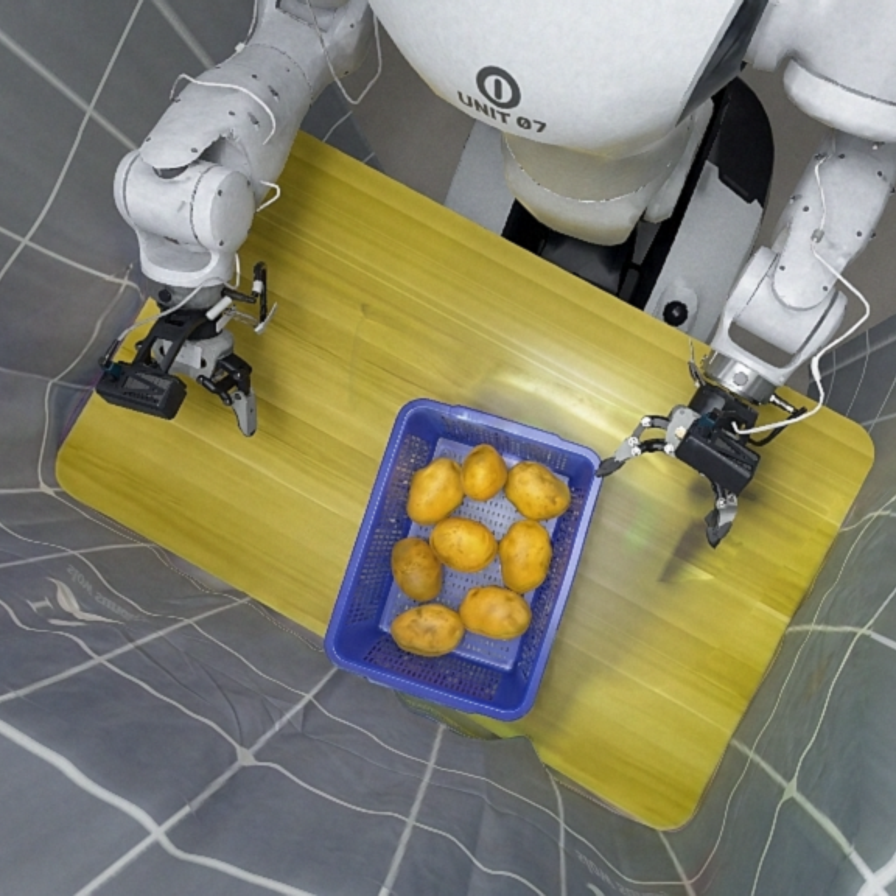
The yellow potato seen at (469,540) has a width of 83 mm.
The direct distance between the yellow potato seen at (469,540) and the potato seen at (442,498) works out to 64 mm.
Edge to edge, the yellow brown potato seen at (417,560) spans 61 mm.
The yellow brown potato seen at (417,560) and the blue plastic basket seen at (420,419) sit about 178 mm from each other.
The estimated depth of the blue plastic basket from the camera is 945 mm.
